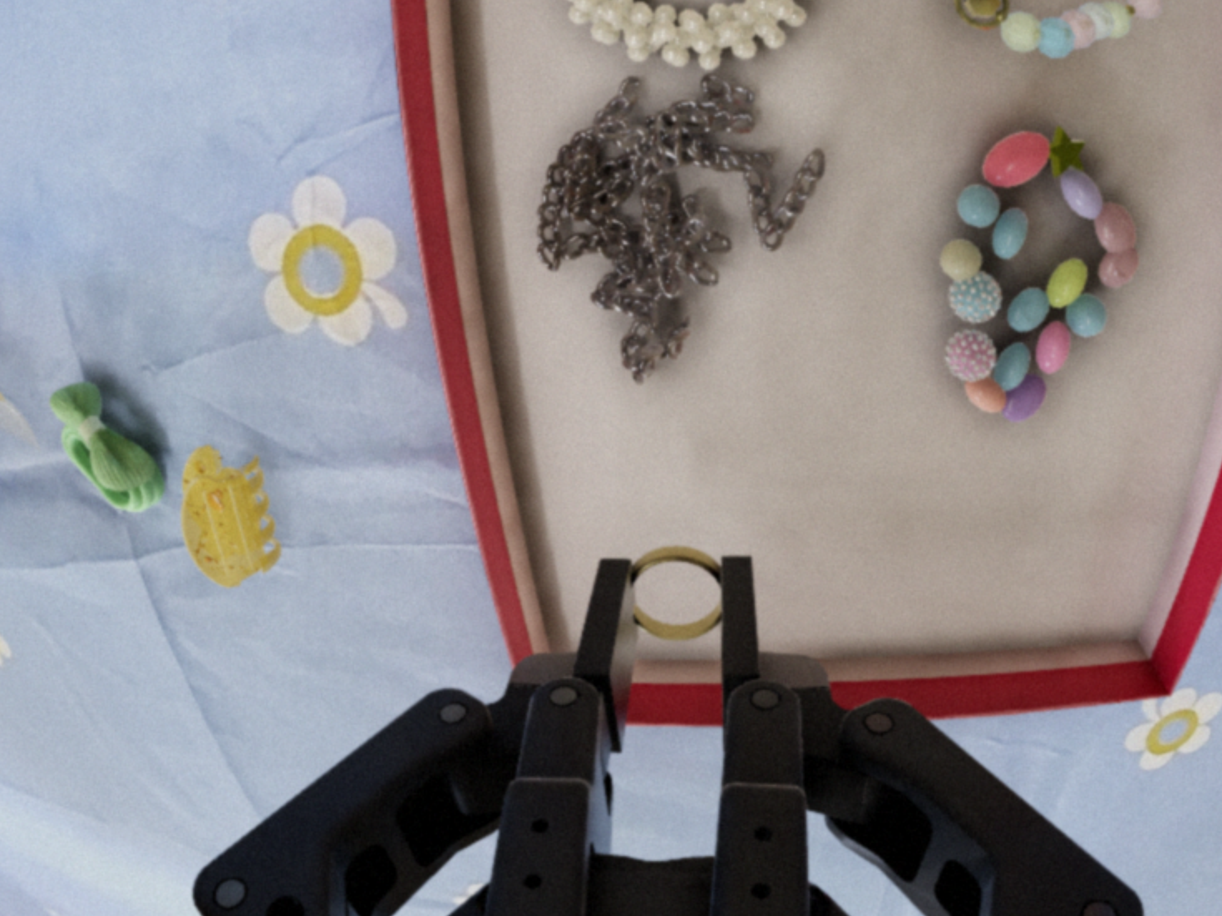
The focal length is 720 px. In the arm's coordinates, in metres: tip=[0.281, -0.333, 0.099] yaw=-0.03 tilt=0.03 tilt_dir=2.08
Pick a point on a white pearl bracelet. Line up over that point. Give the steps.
White pearl bracelet: pixel (606, 15)
Where the gripper would land: (687, 503)
Offset right in the image ≈ -0.014 m
Offset up in the image ≈ 0.124 m
Image right, in the arm's axes = (cos(yaw), sin(yaw)) = (cos(-0.03), sin(-0.03)) = (1.000, -0.030)
Image up, in the arm's axes = (-sin(yaw), cos(yaw)) = (0.030, 1.000)
Move = offset right * image right + offset up * image up = -0.014 * (1.000, -0.030) + 0.124 * (0.030, 1.000) = (-0.010, 0.124) m
New position = tip + move = (0.281, -0.333) + (-0.010, 0.124) = (0.271, -0.209) m
Length of the move = sqrt((-0.010)^2 + 0.124^2) = 0.124 m
Lined up already (within 0.02 m)? 0.124 >= 0.02, so no
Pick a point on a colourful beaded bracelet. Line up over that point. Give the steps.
Colourful beaded bracelet: pixel (1028, 148)
Where the gripper would land: (687, 503)
Offset right in the image ≈ 0.077 m
Offset up in the image ≈ 0.098 m
Image right, in the arm's axes = (cos(yaw), sin(yaw)) = (cos(-0.03), sin(-0.03)) = (1.000, -0.030)
Image up, in the arm's axes = (-sin(yaw), cos(yaw)) = (0.030, 1.000)
Move = offset right * image right + offset up * image up = 0.077 * (1.000, -0.030) + 0.098 * (0.030, 1.000) = (0.080, 0.096) m
New position = tip + move = (0.281, -0.333) + (0.080, 0.096) = (0.361, -0.237) m
Length of the move = sqrt(0.080^2 + 0.096^2) = 0.125 m
Lined up already (within 0.02 m)? 0.125 >= 0.02, so no
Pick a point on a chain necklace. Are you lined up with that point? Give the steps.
Chain necklace: pixel (659, 221)
Where the gripper would land: (687, 503)
Offset right in the image ≈ -0.004 m
Offset up in the image ≈ 0.077 m
Image right, in the arm's axes = (cos(yaw), sin(yaw)) = (cos(-0.03), sin(-0.03)) = (1.000, -0.030)
Image up, in the arm's axes = (-sin(yaw), cos(yaw)) = (0.030, 1.000)
Move = offset right * image right + offset up * image up = -0.004 * (1.000, -0.030) + 0.077 * (0.030, 1.000) = (-0.002, 0.077) m
New position = tip + move = (0.281, -0.333) + (-0.002, 0.077) = (0.279, -0.256) m
Length of the move = sqrt((-0.002)^2 + 0.077^2) = 0.077 m
Lined up (within 0.02 m)? 0.077 >= 0.02, so no
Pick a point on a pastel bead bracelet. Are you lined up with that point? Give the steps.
Pastel bead bracelet: pixel (1021, 29)
Where the gripper would land: (687, 503)
Offset right in the image ≈ 0.068 m
Offset up in the image ≈ 0.123 m
Image right, in the arm's axes = (cos(yaw), sin(yaw)) = (cos(-0.03), sin(-0.03)) = (1.000, -0.030)
Image up, in the arm's axes = (-sin(yaw), cos(yaw)) = (0.030, 1.000)
Move = offset right * image right + offset up * image up = 0.068 * (1.000, -0.030) + 0.123 * (0.030, 1.000) = (0.072, 0.121) m
New position = tip + move = (0.281, -0.333) + (0.072, 0.121) = (0.353, -0.212) m
Length of the move = sqrt(0.072^2 + 0.121^2) = 0.141 m
Lined up (within 0.02 m)? 0.141 >= 0.02, so no
